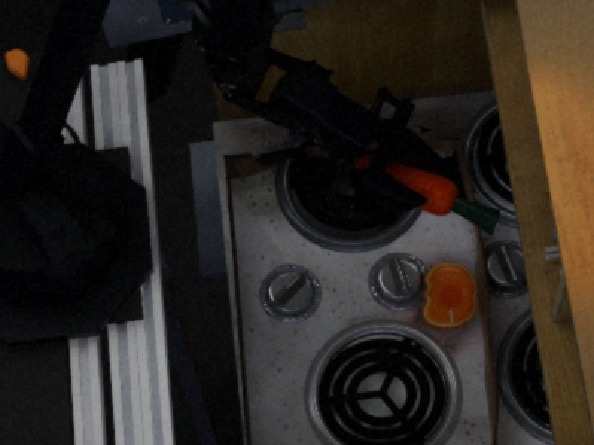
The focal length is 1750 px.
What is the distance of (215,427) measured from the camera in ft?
6.844

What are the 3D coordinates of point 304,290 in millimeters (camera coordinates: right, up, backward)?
(7, -60, -1539)

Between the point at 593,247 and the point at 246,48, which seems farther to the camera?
the point at 246,48

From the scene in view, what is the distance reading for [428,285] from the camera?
1528 mm

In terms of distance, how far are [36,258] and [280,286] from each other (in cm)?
36.9

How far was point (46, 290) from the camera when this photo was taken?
124.4 centimetres

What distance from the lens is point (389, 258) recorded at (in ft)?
5.097

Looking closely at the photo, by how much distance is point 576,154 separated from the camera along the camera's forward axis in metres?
1.134

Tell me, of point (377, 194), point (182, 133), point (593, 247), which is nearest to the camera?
point (593, 247)

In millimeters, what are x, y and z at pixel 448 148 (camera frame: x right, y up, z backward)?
(138, 68, -1592)

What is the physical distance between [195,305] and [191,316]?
0.015m

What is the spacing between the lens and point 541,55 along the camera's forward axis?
3.812 feet

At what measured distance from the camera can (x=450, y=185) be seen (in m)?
1.314

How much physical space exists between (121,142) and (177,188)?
3.092ft

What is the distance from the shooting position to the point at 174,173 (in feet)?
7.477

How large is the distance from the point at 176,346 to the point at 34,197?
60.6 cm

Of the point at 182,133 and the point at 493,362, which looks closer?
the point at 493,362

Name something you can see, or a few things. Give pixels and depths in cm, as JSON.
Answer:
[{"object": "orange toy fruit slice", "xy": [457, 304], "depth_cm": 152.3}]
